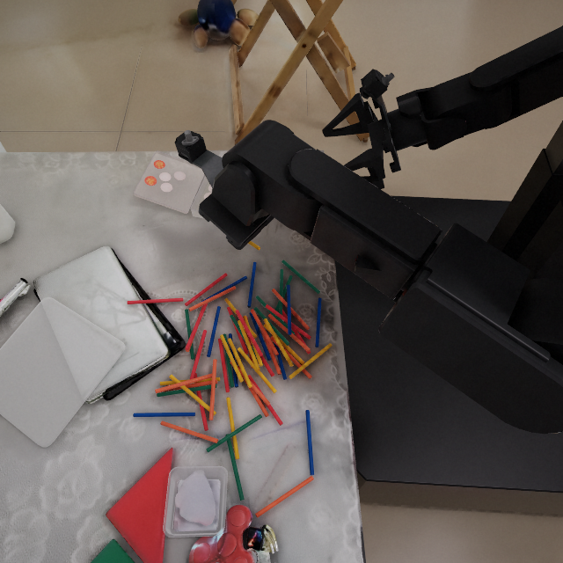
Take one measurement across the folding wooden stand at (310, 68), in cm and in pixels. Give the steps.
Physical span ≈ 45.6 cm
Edge pixels: (230, 74), (356, 65)
Span in the image = sqrt((356 - 230)^2 + (74 - 65)^2) = 126 px
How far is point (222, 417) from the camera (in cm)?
59.0
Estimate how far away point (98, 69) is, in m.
1.732
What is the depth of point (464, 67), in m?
1.748
